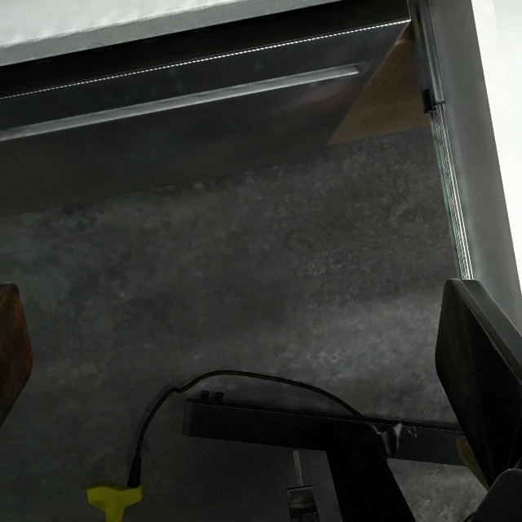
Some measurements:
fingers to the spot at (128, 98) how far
around 12.9 in
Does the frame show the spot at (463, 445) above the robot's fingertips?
no
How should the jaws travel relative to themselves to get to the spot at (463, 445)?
right 6.8 in, down 10.9 in and forward 10.2 in
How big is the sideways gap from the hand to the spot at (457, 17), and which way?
right 5.4 in
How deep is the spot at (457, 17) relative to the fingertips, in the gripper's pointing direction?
around 12.3 in
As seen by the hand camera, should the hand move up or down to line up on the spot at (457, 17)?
up
